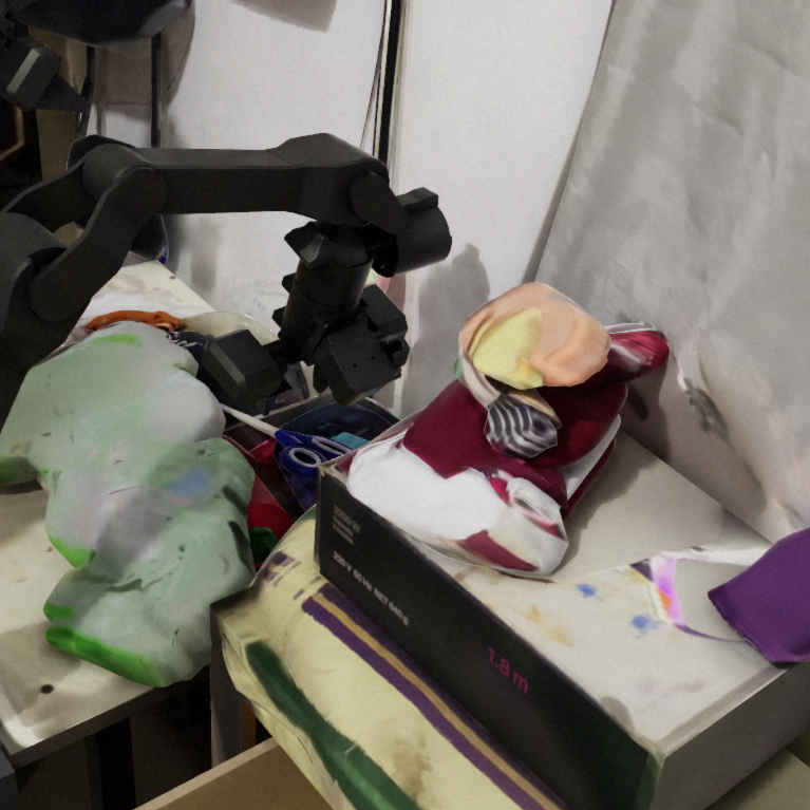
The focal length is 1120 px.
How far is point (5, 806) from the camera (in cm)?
83.5
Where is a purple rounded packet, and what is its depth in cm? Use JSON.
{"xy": [786, 619], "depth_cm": 75.3}
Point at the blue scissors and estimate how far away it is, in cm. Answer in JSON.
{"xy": [308, 445], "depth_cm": 109.8}
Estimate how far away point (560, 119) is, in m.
0.933
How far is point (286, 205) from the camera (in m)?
0.835
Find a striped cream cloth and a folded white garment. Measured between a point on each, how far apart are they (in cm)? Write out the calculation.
Striped cream cloth: at (425, 751), depth ≈ 76.7 cm
Folded white garment: at (438, 520), depth ≈ 77.2 cm
Difference across the image ≈ 15.7 cm
Depth difference = 77.2 - 76.7 = 0.5 cm
Total distance = √(difference across the image² + depth difference²) = √(15.7² + 0.5²) = 15.7 cm
